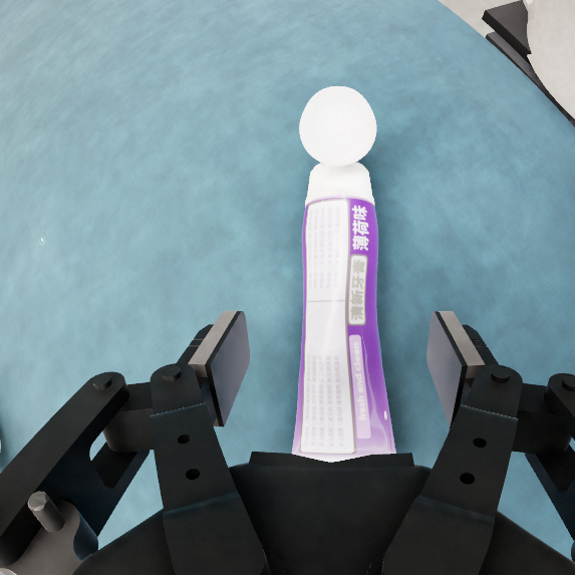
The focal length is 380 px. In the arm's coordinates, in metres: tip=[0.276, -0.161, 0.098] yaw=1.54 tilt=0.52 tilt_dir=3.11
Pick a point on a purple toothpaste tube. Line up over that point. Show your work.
Purple toothpaste tube: pixel (334, 299)
Where the gripper would land: (338, 337)
Error right in the image ≈ -0.002 m
Error up in the image ≈ 0.016 m
Image right, in the arm's axes = (cos(yaw), sin(yaw)) = (cos(1.54), sin(1.54)) = (0.031, 1.000)
Image up, in the arm's axes = (-sin(yaw), cos(yaw)) = (-1.000, 0.031)
Move = error right × image right + error up × image up = -0.002 × (0.031, 1.000) + 0.016 × (-1.000, 0.031) = (-0.016, -0.002) m
Target = tip + move = (0.276, -0.161) + (-0.016, -0.002) = (0.260, -0.163) m
Length of the move = √((-0.016)² + (-0.002)²) = 0.016 m
Already lined up (within 0.02 m)? 0.016 < 0.02, so yes
